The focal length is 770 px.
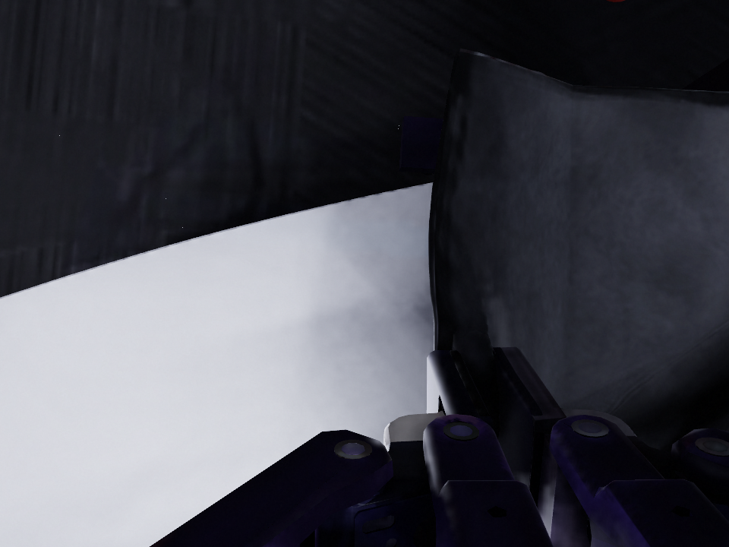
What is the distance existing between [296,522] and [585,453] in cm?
4.6

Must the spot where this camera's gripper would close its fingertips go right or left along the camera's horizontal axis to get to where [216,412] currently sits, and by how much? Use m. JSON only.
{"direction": "left", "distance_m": 0.071}

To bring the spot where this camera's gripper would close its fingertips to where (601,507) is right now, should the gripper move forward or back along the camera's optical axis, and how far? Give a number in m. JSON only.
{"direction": "back", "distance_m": 0.066}

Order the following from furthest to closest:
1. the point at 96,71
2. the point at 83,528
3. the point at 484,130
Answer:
the point at 96,71, the point at 83,528, the point at 484,130

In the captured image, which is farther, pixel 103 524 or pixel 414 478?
pixel 103 524

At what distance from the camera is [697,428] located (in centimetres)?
24.3

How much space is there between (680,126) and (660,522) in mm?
186

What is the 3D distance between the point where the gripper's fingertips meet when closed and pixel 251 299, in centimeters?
10.0

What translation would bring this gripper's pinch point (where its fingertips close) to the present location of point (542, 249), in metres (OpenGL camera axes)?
(0.028, 0.032, -0.051)

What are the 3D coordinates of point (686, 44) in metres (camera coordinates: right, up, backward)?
(0.427, 0.304, -1.040)

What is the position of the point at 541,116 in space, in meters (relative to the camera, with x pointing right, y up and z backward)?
(0.051, 0.045, -0.225)

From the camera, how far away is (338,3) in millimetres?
1020

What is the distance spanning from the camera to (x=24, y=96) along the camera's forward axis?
0.990 metres

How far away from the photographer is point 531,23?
1031 mm

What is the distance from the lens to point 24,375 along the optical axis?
24.6 cm

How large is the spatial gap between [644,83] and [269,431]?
0.931 m

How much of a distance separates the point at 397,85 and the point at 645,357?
0.818 m

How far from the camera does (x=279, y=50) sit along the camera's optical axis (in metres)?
1.012

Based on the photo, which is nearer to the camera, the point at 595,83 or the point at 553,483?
the point at 553,483

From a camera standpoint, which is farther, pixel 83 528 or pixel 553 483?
pixel 83 528

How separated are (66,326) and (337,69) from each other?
82.0 cm

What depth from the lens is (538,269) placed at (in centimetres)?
22.2

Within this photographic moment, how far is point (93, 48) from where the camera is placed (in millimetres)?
999

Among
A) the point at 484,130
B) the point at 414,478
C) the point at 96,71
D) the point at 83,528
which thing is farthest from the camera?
the point at 96,71

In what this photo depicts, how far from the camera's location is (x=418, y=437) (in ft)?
0.444

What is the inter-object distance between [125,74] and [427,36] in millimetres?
400

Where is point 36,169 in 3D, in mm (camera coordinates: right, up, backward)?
(-425, 135, -984)
